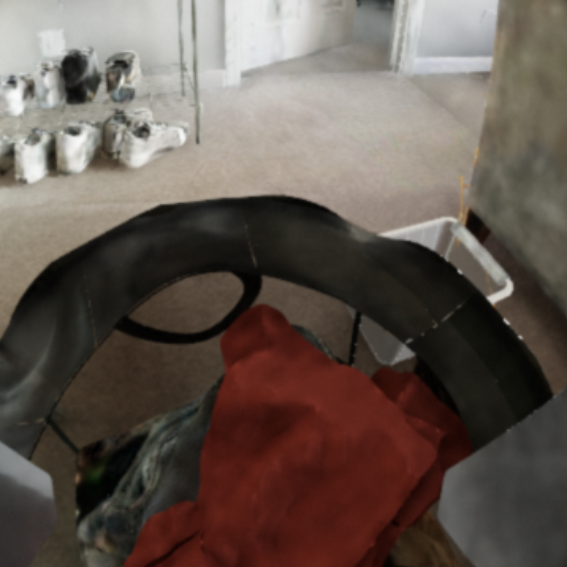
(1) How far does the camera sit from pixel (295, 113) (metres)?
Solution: 1.58 m
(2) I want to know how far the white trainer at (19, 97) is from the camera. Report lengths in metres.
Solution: 1.20 m
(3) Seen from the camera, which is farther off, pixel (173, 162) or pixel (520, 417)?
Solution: pixel (173, 162)
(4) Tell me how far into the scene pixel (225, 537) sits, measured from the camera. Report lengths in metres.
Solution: 0.24 m
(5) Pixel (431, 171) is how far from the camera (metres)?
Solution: 1.37 m
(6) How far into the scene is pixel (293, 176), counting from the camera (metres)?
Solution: 1.30 m
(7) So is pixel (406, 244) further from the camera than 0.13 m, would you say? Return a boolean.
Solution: true
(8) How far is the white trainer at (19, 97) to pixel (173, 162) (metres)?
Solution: 0.59 m
